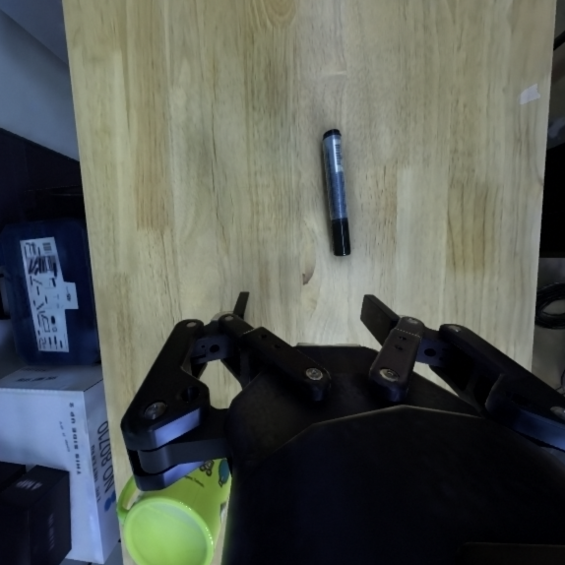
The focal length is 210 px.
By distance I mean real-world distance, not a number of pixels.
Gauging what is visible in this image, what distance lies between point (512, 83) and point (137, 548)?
56.0cm

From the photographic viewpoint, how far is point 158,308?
0.261 meters

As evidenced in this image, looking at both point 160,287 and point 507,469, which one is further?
point 160,287

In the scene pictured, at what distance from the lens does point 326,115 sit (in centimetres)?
22.1

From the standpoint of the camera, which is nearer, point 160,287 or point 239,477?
point 239,477

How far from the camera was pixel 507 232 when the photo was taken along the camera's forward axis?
230 mm

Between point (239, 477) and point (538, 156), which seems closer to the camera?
point (239, 477)

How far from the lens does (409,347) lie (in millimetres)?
91

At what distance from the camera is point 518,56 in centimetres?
20.6

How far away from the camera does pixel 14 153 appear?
54.4 cm

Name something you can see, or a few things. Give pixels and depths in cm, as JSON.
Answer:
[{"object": "marker", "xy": [333, 155], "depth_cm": 20.8}, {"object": "black box", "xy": [37, 529], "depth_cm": 41.9}]

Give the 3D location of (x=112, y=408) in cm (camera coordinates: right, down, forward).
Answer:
(-23.7, 17.1, 28.4)

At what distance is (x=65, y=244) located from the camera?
1.576 feet

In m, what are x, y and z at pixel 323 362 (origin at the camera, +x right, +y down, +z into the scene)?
(0.016, 0.032, 0.088)

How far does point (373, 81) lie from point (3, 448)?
1.004m

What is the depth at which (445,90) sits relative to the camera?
0.213 metres

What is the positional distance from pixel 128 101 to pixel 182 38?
0.093 meters

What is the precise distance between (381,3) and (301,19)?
0.260 feet
